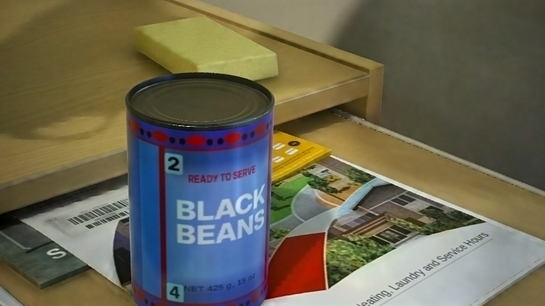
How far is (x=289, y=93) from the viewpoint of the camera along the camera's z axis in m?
0.706

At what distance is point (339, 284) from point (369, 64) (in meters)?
0.278

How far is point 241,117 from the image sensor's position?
453 mm

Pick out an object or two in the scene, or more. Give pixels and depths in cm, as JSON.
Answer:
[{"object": "pale yellow block", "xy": [223, 54], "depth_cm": 71.9}, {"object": "blue tin", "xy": [194, 175], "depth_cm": 44.5}]

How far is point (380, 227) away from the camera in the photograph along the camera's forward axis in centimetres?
58.6

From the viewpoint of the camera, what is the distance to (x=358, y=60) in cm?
76.6

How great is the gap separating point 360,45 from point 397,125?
0.278 feet

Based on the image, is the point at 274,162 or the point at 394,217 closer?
the point at 394,217

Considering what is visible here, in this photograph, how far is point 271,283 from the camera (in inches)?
20.55

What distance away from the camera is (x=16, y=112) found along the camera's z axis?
65.9cm

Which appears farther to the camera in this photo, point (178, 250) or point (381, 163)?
point (381, 163)

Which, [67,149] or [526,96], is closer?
[67,149]

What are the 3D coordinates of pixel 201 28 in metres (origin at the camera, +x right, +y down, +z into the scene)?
(-0.059, -0.103, 0.780)

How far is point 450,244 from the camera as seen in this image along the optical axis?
0.567 meters

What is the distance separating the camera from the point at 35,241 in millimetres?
558

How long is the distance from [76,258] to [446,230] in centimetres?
22.4

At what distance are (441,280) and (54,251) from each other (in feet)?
0.732

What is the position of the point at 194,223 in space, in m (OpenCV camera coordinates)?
(-0.038, 0.034, 0.455)
